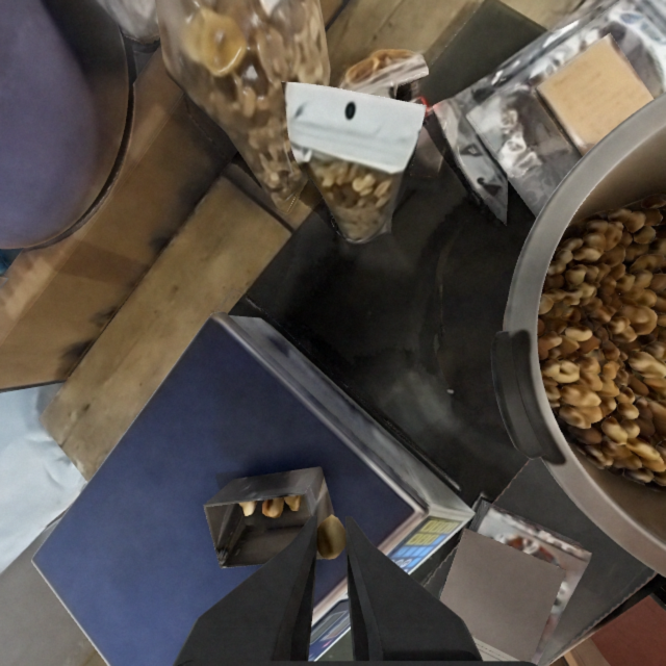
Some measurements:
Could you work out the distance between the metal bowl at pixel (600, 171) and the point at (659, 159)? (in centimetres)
8
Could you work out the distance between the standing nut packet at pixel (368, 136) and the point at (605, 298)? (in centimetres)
23
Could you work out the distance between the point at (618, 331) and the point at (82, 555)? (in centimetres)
52
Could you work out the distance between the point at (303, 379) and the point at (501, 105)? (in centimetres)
36
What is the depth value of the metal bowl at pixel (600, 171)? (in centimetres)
13
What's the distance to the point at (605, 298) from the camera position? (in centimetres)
20
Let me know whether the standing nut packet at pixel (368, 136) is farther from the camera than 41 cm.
No.
